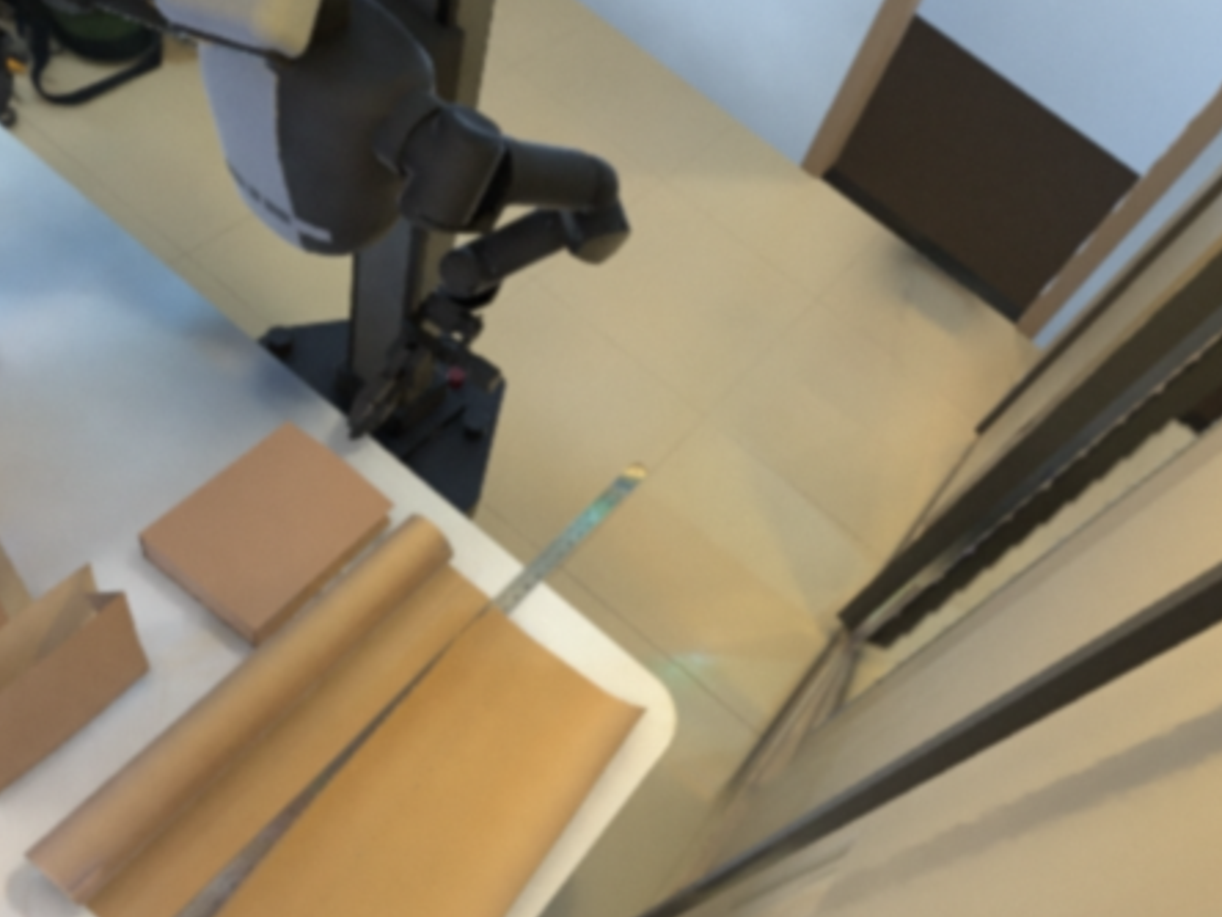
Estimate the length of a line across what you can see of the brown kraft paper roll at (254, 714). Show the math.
True span ≈ 17.8 cm
Edges: (220, 680), (316, 776)
Span in pixels = √((316 − 220)² + (776 − 680)²) = 136 px
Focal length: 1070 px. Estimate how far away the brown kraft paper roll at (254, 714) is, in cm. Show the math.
Distance = focal length × true span ÷ span in pixels = 1070 × 17.8 ÷ 136 = 140.0 cm
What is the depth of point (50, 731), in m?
1.28
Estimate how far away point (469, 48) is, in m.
1.46
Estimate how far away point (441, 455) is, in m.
2.22
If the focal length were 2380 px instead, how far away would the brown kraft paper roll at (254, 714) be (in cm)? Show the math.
Distance = focal length × true span ÷ span in pixels = 2380 × 17.8 ÷ 136 = 311.5 cm
